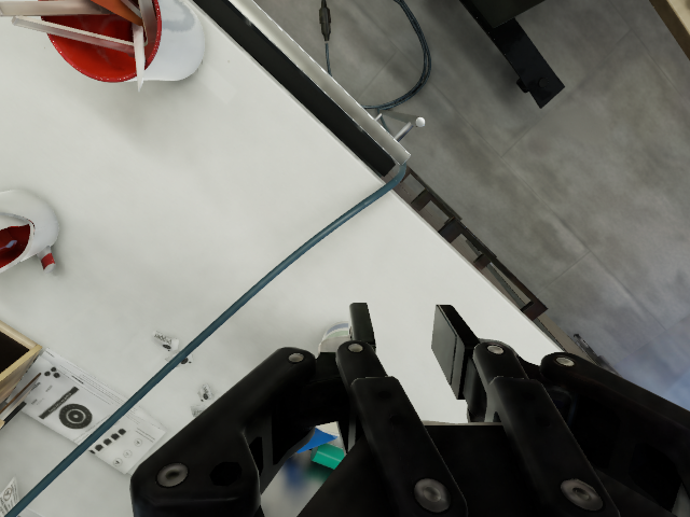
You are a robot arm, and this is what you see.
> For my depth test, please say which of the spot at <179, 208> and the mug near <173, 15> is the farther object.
the spot at <179, 208>
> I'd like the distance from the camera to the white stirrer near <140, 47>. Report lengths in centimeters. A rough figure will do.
30 centimeters
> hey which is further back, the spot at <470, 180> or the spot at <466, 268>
the spot at <470, 180>
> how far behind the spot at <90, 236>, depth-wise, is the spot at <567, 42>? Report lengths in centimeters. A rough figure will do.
69 centimeters
